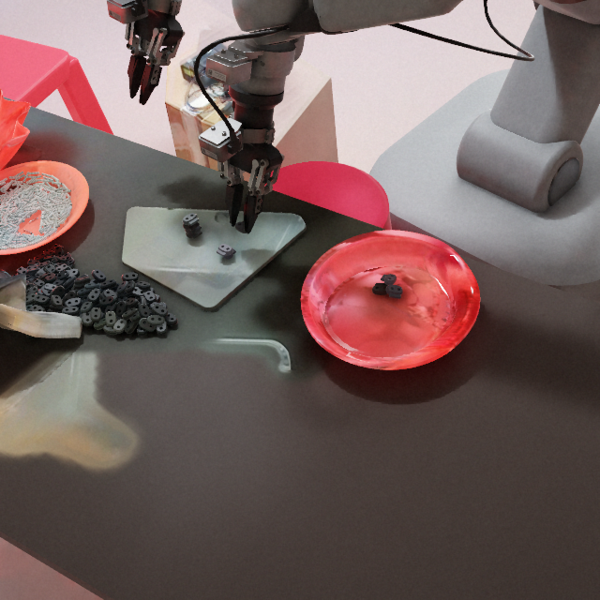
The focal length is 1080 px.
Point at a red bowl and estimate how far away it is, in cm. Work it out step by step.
Position in the image: (436, 267)
Opposite edges: (301, 300), (479, 300)
Span in the image = 479 - 301 = 178 px
Real span ≈ 21.8 cm
Depth = focal length · real span / span in the image = 1080 · 21.8 / 178 = 132.3 cm
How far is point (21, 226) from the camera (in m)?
1.547
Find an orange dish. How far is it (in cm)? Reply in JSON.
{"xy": [77, 187], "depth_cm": 156.8}
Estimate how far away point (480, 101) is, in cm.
223.8
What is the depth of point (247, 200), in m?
1.403
